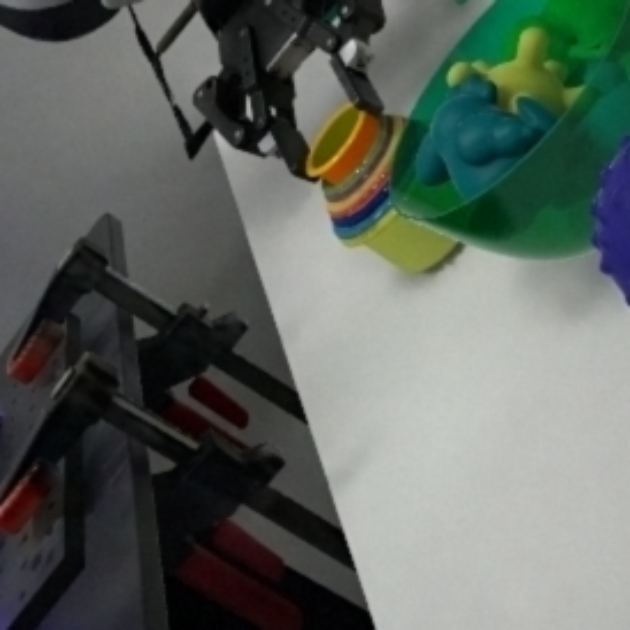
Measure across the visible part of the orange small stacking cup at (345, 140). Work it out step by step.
Physical span ~ 4.2 cm
Opposite edges: (321, 176), (364, 113)
Span in pixels = sqrt((364 - 321)**2 + (176 - 113)**2) = 76 px
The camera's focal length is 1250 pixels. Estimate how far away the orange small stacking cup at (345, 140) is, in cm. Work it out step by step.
Depth = focal length * physical span / span in pixels = 1250 * 4.2 / 76 = 69.1 cm
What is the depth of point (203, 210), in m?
1.36
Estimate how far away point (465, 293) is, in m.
0.67
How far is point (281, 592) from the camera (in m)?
0.81
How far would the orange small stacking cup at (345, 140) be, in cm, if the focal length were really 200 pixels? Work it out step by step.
Depth = focal length * physical span / span in pixels = 200 * 4.2 / 76 = 11.1 cm
